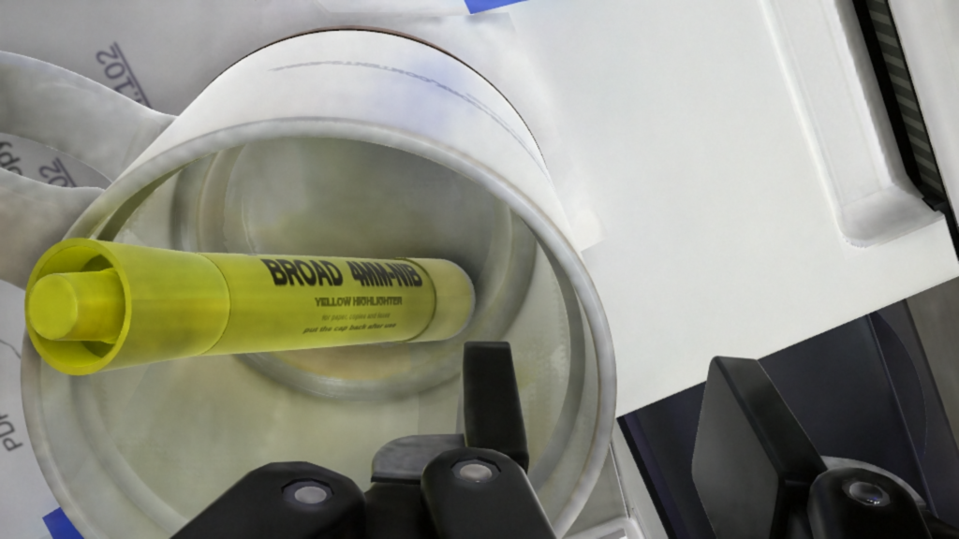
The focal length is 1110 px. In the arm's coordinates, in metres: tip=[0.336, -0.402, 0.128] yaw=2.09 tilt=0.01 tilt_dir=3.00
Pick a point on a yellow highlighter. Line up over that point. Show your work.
Yellow highlighter: at (320, 313)
Where the gripper would land: (547, 244)
Offset right in the picture ≈ -0.046 m
Offset up in the picture ≈ 0.003 m
Picture right, in the arm's axes = (cos(yaw), sin(yaw)) = (cos(2.09), sin(2.09)) = (-0.496, 0.868)
Picture up, in the arm's axes = (-sin(yaw), cos(yaw)) = (-0.868, -0.496)
Move = offset right × picture right + offset up × picture up = -0.046 × (-0.496, 0.868) + 0.003 × (-0.868, -0.496) = (0.020, -0.041) m
Goal = tip + move = (0.336, -0.402) + (0.020, -0.041) = (0.356, -0.443) m
Distance to move = √(0.020² + (-0.041)²) = 0.046 m
Lined up before the move (within 0.02 m)? 0.046 ≥ 0.02, so no
